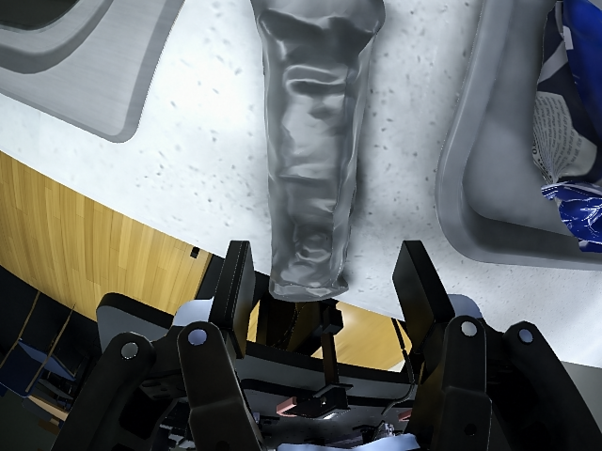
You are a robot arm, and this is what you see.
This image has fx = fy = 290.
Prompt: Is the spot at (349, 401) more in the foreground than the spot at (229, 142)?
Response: No.

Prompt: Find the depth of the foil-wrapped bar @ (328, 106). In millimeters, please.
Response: About 90mm.

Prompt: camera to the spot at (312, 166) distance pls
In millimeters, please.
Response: About 103mm.

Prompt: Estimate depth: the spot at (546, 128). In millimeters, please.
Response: About 90mm.

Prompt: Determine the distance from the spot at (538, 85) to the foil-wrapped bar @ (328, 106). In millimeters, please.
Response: About 100mm.

